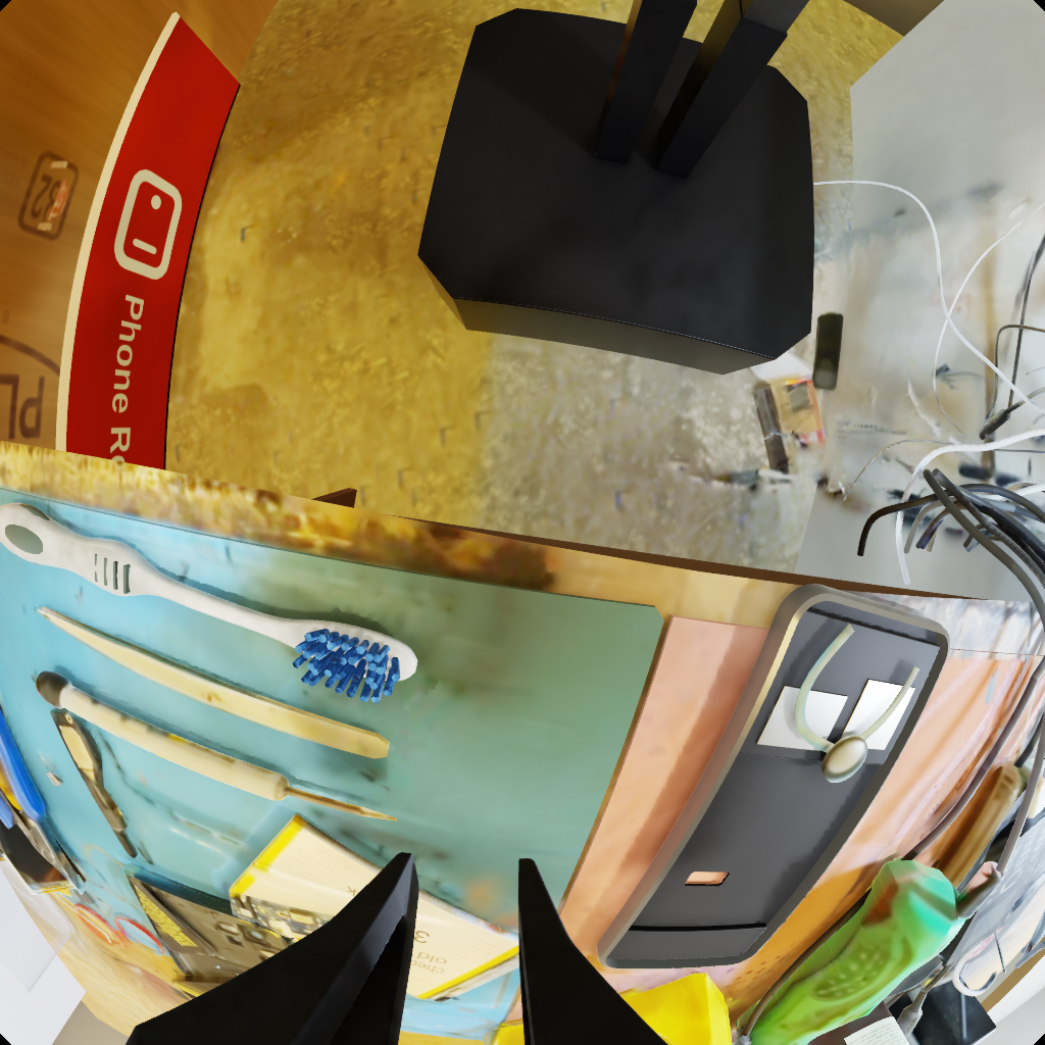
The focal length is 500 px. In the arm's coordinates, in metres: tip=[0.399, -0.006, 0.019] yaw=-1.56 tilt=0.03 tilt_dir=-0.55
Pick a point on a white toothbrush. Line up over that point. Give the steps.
White toothbrush: pixel (22, 535)
Going straight down, the gripper lands at: (474, 801)
Gap right in the image ~ -0.136 m
Gap up in the image ~ 0.074 m
Image right, in the arm's axes = (cos(yaw), sin(yaw)) = (cos(-1.56), sin(-1.56)) = (0.011, -1.000)
Image up, in the arm's axes = (-sin(yaw), cos(yaw)) = (1.000, 0.011)
Move = gap right * image right + gap up * image up = -0.136 * (0.011, -1.000) + 0.074 * (1.000, 0.011) = (0.073, 0.137) m
Target = tip + move = (0.399, -0.006) + (0.073, 0.137) = (0.472, 0.131) m
Length of the move = sqrt(0.073**2 + 0.137**2) = 0.155 m
Lined up before the move (within 0.02 m)? 0.155 >= 0.02, so no
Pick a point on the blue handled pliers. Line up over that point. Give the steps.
Blue handled pliers: pixel (30, 805)
Going straight down, the gripper lands at: (474, 801)
Gap right in the image ~ -0.201 m
Gap up in the image ~ -0.047 m
Image right, in the arm's axes = (cos(yaw), sin(yaw)) = (cos(-1.56), sin(-1.56)) = (0.011, -1.000)
Image up, in the arm's axes = (-sin(yaw), cos(yaw)) = (1.000, 0.011)
Move = gap right * image right + gap up * image up = -0.201 * (0.011, -1.000) + (-0.047) * (1.000, 0.011) = (-0.049, 0.200) m
Target = tip + move = (0.399, -0.006) + (-0.049, 0.200) = (0.350, 0.194) m
Length of the move = sqrt((-0.049)**2 + 0.200**2) = 0.206 m
Lined up before the move (within 0.02 m)? 0.206 >= 0.02, so no
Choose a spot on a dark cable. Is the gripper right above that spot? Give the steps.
Dark cable: pixel (1025, 577)
Going straight down, the gripper lands at: (474, 801)
Gap right in the image ~ 0.200 m
Gap up in the image ~ 0.056 m
Image right, in the arm's axes = (cos(yaw), sin(yaw)) = (cos(-1.56), sin(-1.56)) = (0.011, -1.000)
Image up, in the arm's axes = (-sin(yaw), cos(yaw)) = (1.000, 0.011)
Move = gap right * image right + gap up * image up = 0.200 * (0.011, -1.000) + 0.056 * (1.000, 0.011) = (0.058, -0.199) m
Target = tip + move = (0.399, -0.006) + (0.058, -0.199) = (0.457, -0.205) m
Length of the move = sqrt(0.058**2 + (-0.199)**2) = 0.207 m
Lined up (within 0.02 m)? 0.207 >= 0.02, so no
